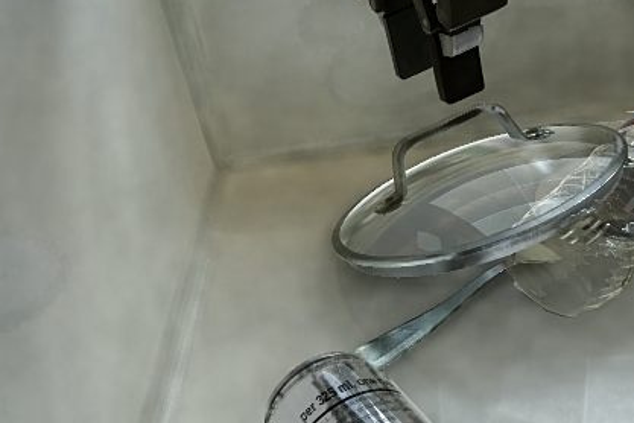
physical length of the clear glass lid near (546, 171) (inches): 6.6
